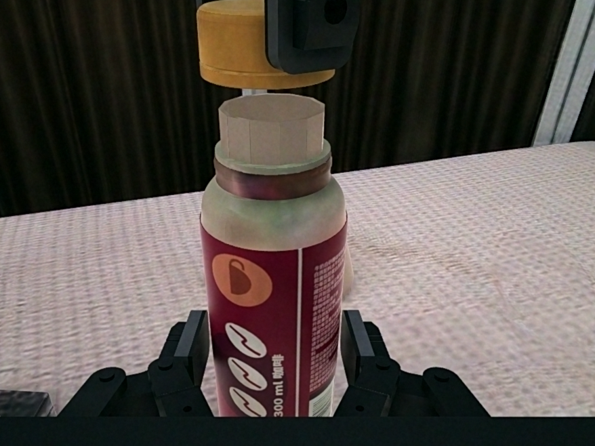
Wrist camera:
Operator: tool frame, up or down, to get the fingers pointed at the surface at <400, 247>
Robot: To aim directly at the surface at <400, 247>, the end effector must shift, in its own frame, down.
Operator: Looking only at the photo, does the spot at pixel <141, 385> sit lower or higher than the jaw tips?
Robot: In the photo, the spot at pixel <141, 385> appears lower than the jaw tips.
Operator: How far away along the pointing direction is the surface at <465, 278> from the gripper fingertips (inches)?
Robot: The surface at <465, 278> is 5.9 in ahead.
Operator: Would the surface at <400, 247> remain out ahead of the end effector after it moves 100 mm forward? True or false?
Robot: true
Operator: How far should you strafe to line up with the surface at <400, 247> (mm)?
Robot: Close to 105 mm to the right.
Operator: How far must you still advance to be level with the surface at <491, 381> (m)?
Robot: 0.051 m.
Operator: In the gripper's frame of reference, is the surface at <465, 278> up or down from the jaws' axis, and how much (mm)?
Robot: In the gripper's frame, the vertical correction needed to align with the surface at <465, 278> is 46 mm down.
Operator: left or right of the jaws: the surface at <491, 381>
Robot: My answer: right.
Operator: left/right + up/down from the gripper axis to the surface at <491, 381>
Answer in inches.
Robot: Aligning the claw with the surface at <491, 381> in the gripper's own frame takes 4.9 in to the right and 2.6 in down.
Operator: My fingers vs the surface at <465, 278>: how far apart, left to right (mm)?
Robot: For the surface at <465, 278>: 145 mm to the right.
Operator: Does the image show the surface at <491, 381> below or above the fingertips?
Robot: In the image, the surface at <491, 381> is below the fingertips.
